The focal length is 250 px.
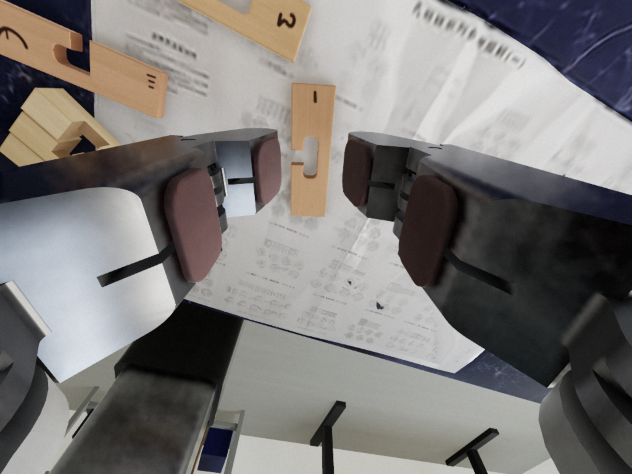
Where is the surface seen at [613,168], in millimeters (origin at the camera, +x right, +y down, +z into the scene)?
(227, -53, 189)

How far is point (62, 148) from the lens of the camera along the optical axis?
17.2 cm

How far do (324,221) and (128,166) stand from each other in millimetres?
164

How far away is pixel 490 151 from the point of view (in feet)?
0.601

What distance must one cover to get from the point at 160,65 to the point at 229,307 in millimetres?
208

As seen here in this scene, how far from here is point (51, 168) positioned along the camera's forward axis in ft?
0.169

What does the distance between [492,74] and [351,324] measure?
0.242 m

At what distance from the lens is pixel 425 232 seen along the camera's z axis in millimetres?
67

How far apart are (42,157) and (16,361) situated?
0.208 meters

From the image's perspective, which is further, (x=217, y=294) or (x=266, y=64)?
(x=217, y=294)

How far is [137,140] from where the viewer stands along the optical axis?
18.0 centimetres

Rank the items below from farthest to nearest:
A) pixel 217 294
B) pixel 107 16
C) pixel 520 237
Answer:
pixel 217 294 > pixel 107 16 > pixel 520 237

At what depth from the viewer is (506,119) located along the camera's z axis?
17.3cm

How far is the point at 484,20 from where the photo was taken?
0.145m

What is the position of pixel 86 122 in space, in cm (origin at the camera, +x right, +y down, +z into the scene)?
(-15.4, -7.7, 16.5)

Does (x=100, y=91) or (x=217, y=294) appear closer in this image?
(x=100, y=91)

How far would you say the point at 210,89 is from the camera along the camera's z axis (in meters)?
0.165
